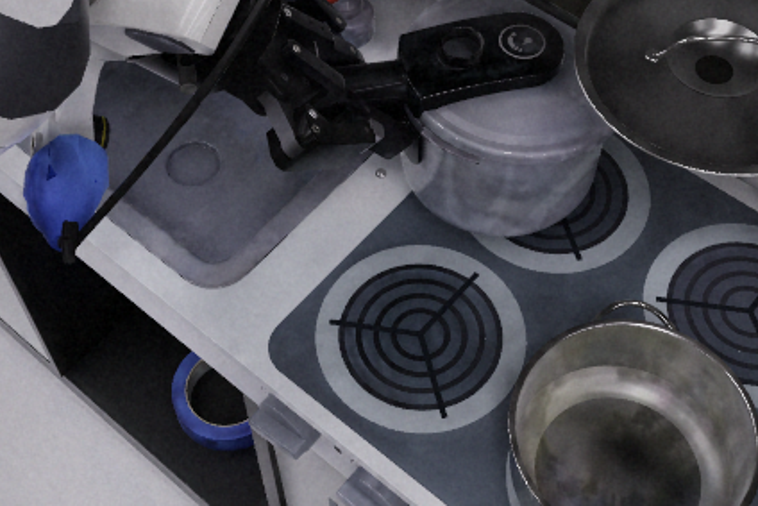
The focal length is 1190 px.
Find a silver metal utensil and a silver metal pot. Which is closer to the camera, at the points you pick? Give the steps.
Silver metal utensil: pixel (640, 61), depth ≈ 50.3 cm
Silver metal pot: pixel (569, 422), depth ≈ 63.6 cm
Comparison: 50.3 < 63.6
Closer: silver metal utensil
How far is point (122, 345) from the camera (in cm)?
116.9
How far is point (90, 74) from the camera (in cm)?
56.9
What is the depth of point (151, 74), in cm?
88.3
